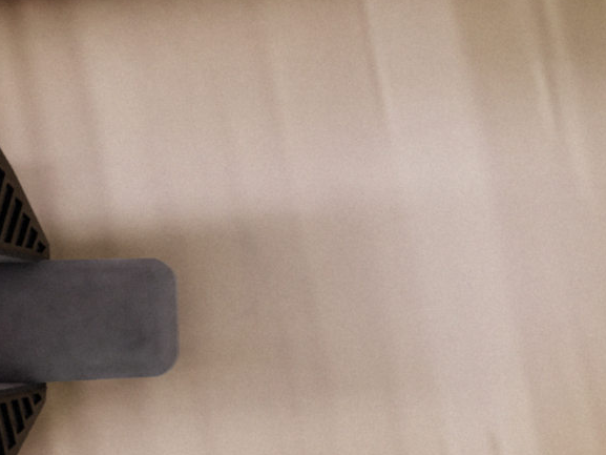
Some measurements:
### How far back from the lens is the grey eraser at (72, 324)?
Depth: 199 mm.

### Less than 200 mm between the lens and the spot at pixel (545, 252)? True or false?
False

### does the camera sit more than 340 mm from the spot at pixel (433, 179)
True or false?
False

